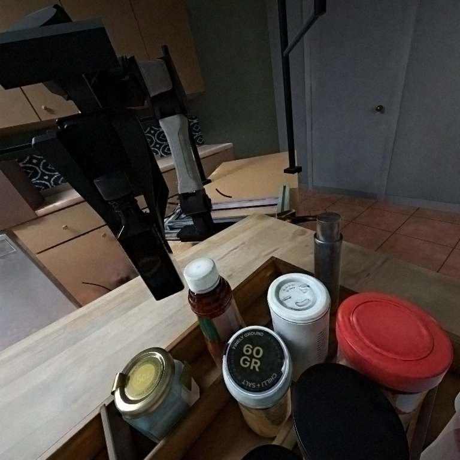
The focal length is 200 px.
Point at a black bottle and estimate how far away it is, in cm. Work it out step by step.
Location: (153, 265)
Endpoints: (115, 198), (175, 293)
Span in pixels = √((175 − 115)² + (293 − 198)²) = 112 px
Actual span ≈ 12.7 cm
Depth = focal length × actual span / span in pixels = 200 × 12.7 / 112 = 22.7 cm
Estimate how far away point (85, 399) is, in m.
0.245
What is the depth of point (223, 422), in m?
0.190
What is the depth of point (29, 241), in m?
1.276
